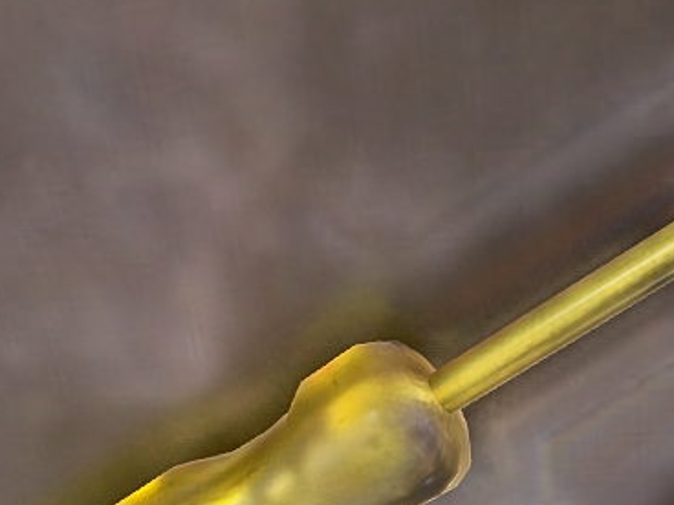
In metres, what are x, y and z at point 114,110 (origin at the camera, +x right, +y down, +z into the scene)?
(-0.021, -0.013, 0.100)

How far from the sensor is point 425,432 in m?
0.09

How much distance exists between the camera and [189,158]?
0.332ft

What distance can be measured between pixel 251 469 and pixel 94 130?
0.118 feet

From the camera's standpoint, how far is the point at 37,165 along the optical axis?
0.10 meters

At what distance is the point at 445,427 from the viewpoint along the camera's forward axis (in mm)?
97

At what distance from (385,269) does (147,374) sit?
0.03 metres

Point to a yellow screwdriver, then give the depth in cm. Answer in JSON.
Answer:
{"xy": [372, 408], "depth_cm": 9.4}

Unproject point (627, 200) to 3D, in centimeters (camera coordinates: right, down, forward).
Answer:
(2.8, -0.5, 10.0)

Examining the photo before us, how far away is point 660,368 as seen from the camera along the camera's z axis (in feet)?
0.35

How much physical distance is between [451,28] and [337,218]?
21mm

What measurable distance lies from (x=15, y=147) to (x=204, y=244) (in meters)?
0.02

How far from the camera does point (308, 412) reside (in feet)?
0.32

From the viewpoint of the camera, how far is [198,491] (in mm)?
104

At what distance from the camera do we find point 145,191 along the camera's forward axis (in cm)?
10.3
